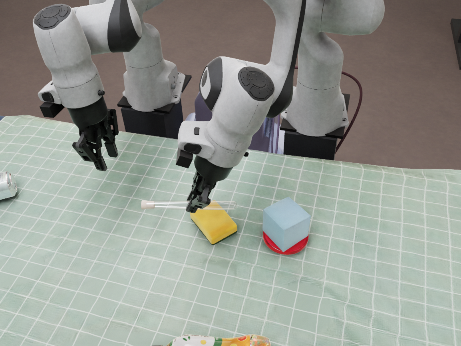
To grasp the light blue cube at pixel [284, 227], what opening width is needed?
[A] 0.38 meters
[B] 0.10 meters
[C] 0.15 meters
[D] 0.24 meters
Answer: B
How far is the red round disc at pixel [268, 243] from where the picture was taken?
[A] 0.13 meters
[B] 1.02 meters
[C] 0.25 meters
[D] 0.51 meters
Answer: B
